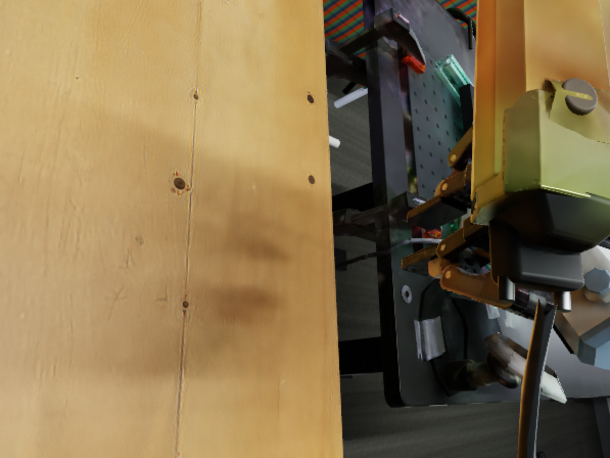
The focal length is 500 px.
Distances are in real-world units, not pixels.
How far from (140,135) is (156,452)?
186 mm

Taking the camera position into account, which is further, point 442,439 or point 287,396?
point 442,439

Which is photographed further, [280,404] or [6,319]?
[280,404]

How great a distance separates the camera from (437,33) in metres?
0.75

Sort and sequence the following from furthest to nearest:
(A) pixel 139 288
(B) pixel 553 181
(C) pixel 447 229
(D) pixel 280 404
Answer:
(C) pixel 447 229 > (D) pixel 280 404 > (A) pixel 139 288 > (B) pixel 553 181

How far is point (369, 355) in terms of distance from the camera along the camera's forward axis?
102.6 centimetres

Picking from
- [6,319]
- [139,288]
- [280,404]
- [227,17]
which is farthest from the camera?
[227,17]

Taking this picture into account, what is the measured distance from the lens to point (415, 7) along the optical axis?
713 mm

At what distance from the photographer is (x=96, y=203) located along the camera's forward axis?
29.0 cm

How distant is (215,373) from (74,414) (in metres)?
0.09

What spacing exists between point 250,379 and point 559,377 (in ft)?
2.12

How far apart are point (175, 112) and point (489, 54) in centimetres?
24.3

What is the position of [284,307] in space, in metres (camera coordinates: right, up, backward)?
(-0.015, -0.058, -0.373)

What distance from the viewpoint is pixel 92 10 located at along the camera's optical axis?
0.32 metres

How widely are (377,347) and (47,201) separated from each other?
836 mm

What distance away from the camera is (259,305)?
357 mm

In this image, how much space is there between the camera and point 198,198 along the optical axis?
1.117 feet

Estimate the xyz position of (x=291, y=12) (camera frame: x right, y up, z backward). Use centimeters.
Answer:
(-1.2, 20.2, -46.5)

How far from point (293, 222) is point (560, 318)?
267 mm

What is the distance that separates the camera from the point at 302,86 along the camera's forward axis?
45.1 cm

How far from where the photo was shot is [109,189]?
11.70 inches

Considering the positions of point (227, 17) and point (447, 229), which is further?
point (447, 229)

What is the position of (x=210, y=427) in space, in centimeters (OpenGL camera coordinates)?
(-5.6, -12.0, -30.8)
